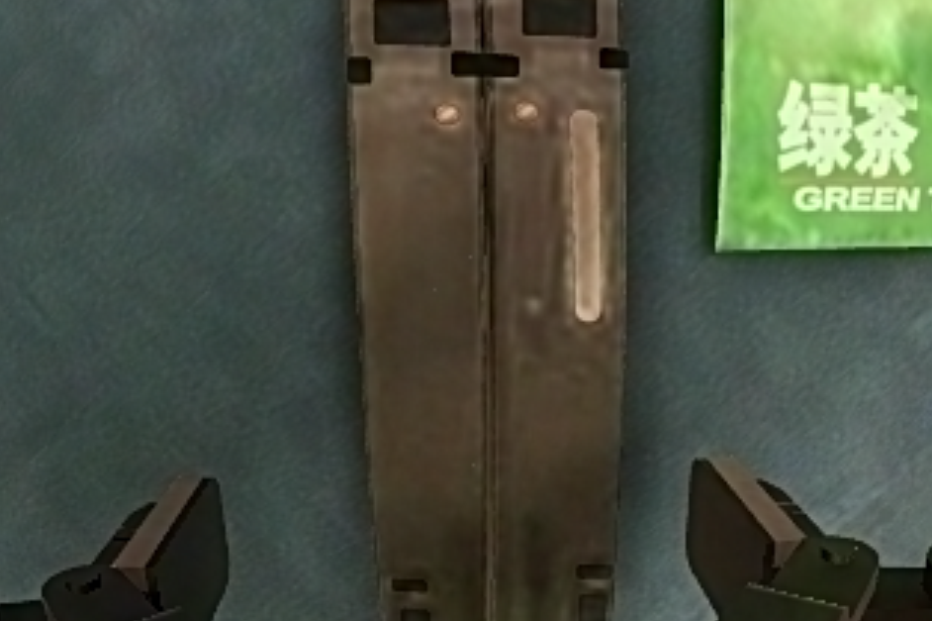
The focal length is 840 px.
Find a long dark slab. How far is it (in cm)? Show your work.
Location: (473, 583)
Edges: (353, 253), (625, 243)
Span in the image = sqrt((625 - 353)^2 + (253 - 243)^2) = 272 px
Actual span ≈ 5.7 cm
Distance = focal length * actual span / span in the image = 840 * 5.7 / 272 = 17.6 cm
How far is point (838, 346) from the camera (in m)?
0.20
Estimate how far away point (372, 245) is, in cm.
17.3
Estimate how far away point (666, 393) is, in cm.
19.7
